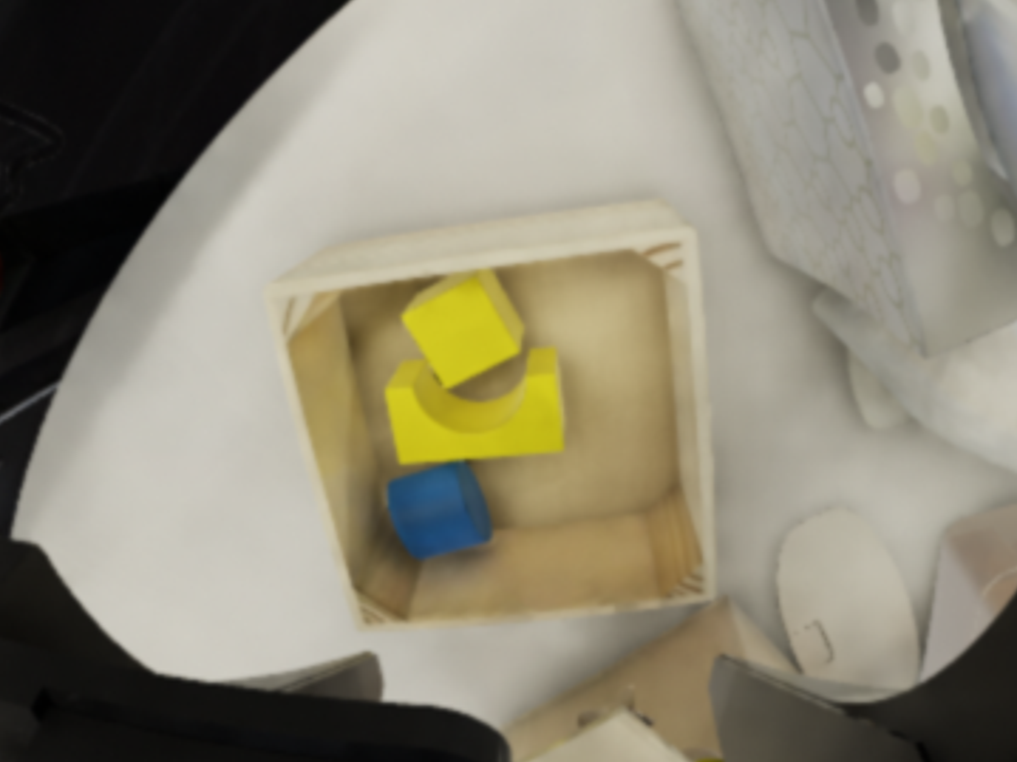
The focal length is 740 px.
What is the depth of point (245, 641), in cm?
33.3
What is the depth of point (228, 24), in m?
0.938
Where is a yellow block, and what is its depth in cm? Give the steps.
Pixel: (449, 437)
Opposite edges: (391, 414), (560, 398)
Size in pixels = √((560 − 391)² + (414 − 398)²) = 170 px
Actual size ≈ 6.0 cm
Depth = focal length × actual size / size in pixels = 740 × 6.0 / 170 = 26.1 cm
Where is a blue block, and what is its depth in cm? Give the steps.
Pixel: (443, 522)
Opposite edges: (393, 524), (483, 497)
Size in pixels = √((483 − 393)² + (524 − 497)²) = 94 px
Actual size ≈ 3.7 cm
Depth = focal length × actual size / size in pixels = 740 × 3.7 / 94 = 29.1 cm
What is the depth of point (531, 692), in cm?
33.7
